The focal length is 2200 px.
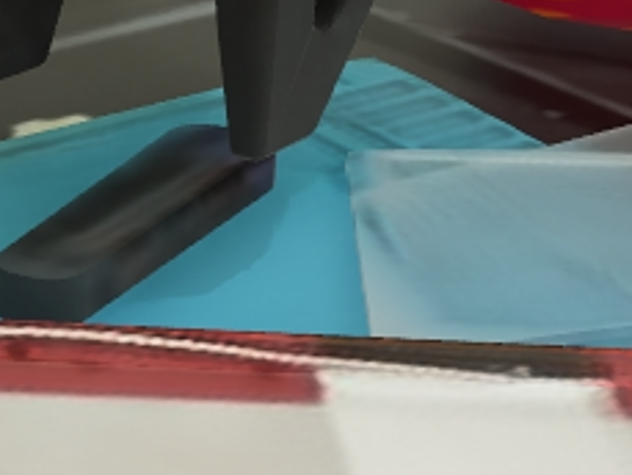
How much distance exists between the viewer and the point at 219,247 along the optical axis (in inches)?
10.52

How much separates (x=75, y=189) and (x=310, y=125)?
0.137 ft

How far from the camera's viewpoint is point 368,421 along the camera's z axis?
215 mm

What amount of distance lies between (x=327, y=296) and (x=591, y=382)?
0.041m

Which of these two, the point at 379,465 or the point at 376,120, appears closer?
the point at 379,465

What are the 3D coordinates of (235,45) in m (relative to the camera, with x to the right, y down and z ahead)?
(-0.008, -0.020, 0.233)

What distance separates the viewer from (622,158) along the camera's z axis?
0.298m

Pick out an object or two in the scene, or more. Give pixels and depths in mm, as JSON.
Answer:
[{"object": "small black bar", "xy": [125, 211], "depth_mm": 259}]

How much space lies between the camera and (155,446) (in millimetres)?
206

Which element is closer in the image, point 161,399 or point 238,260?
point 161,399

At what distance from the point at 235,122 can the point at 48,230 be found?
0.028m

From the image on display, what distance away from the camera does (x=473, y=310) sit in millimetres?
251

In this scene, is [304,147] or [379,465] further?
[304,147]

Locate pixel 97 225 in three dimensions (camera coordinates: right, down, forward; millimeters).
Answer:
(-25, -1, 256)

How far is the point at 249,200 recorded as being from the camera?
27.8 centimetres

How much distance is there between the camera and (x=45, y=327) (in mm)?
225

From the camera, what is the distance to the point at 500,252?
0.875 ft
